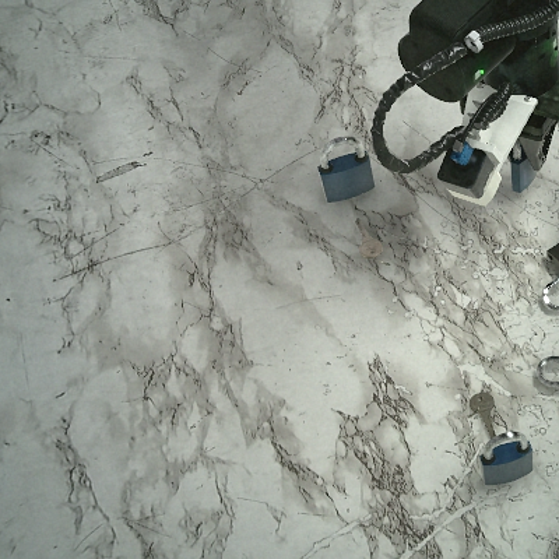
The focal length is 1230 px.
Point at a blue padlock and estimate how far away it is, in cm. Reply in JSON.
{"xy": [520, 453], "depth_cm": 88.2}
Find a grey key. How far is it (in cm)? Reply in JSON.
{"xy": [478, 405], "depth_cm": 94.3}
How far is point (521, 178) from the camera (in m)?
1.02
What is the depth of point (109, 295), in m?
1.04
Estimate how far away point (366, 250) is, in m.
1.04
